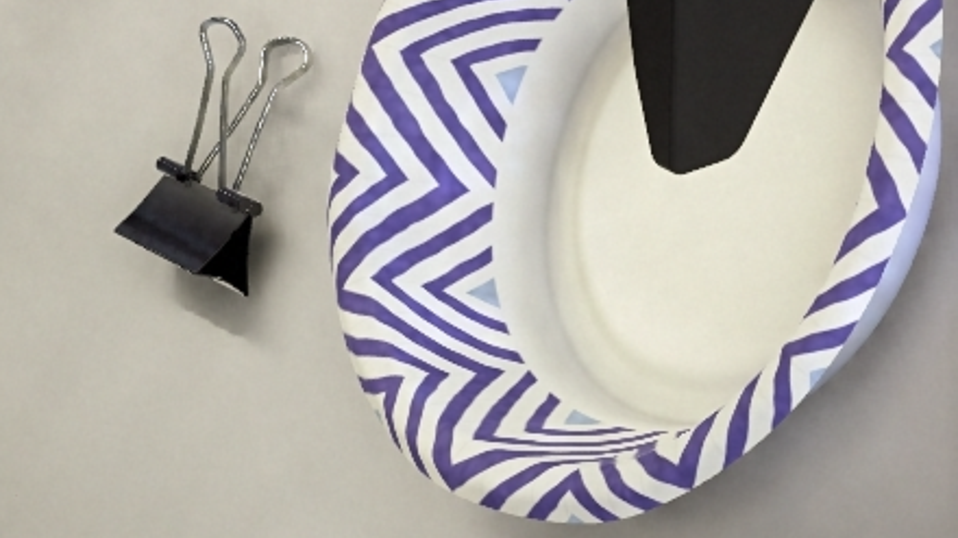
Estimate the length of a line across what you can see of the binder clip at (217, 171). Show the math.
Real size ≈ 5.6 cm
Opposite edges: (178, 267), (273, 39)
Size in the image = √((273 - 178)² + (267 - 39)²) = 247 px
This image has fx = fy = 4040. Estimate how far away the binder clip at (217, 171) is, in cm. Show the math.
Distance = focal length · real size / size in the image = 4040 · 5.6 / 247 = 91.6 cm
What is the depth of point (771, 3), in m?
0.48
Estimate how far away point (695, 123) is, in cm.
48.4
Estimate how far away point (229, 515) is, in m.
0.85
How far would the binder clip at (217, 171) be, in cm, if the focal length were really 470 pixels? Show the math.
Distance = focal length · real size / size in the image = 470 · 5.6 / 247 = 10.7 cm
